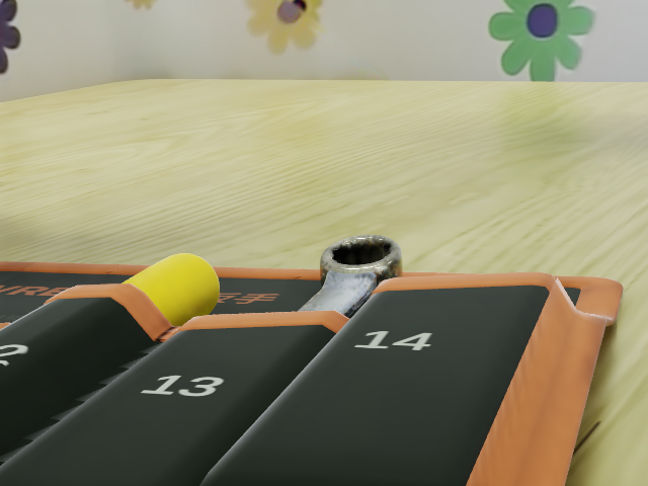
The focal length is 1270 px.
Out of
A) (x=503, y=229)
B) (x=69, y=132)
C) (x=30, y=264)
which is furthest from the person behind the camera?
(x=69, y=132)

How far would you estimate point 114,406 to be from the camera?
214 mm

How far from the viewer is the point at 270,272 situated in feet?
1.145

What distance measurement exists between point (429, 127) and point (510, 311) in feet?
1.332

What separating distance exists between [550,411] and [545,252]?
16.3 centimetres

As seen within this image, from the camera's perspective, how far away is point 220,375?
228 millimetres

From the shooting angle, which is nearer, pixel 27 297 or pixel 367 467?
pixel 367 467

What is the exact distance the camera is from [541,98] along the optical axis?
28.62 inches

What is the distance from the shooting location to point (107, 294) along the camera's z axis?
25.6 cm

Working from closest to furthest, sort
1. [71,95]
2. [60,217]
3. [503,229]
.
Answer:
1. [503,229]
2. [60,217]
3. [71,95]

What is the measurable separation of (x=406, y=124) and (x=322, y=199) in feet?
0.650

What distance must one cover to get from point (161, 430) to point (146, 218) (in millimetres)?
248

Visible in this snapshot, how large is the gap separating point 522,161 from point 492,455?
1.166 feet

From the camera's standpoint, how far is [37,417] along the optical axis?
214mm

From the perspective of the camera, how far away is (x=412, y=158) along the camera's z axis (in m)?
0.543

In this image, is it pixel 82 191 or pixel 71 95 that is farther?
pixel 71 95

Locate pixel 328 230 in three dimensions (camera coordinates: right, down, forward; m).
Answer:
(0.001, -0.004, 0.411)

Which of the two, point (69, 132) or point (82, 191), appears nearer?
point (82, 191)

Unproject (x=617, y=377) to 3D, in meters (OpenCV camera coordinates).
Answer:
(0.060, 0.028, 0.261)

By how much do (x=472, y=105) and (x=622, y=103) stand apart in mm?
82

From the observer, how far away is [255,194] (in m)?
0.478

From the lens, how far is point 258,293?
1.089 feet

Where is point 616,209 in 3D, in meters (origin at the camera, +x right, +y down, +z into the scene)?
(0.097, -0.011, 0.422)
